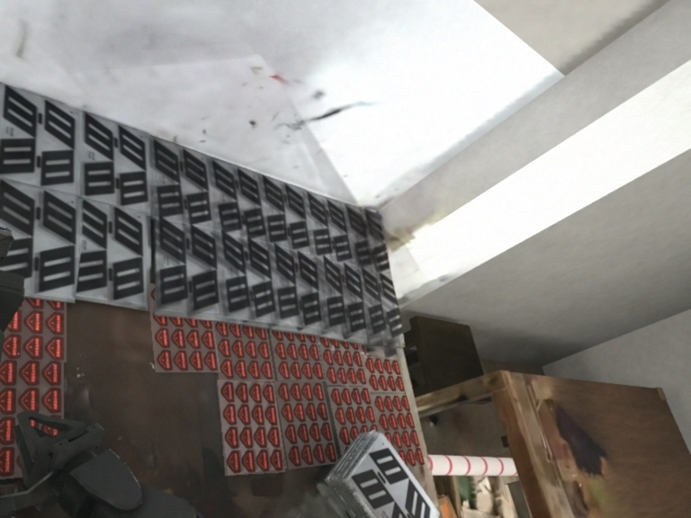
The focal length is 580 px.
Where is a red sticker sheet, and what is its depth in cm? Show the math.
Pixel: (341, 371)
Endpoints: (338, 341), (347, 385)
Span in pixels = √((347 - 338)² + (385 - 341)²) = 45 px
True span ≈ 10.0 cm
Distance from the camera = focal length · true span / span in pixels = 580 · 10.0 / 45 = 128.9 cm
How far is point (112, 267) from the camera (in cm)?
97.5
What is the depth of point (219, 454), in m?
0.95
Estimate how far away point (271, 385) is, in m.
1.09
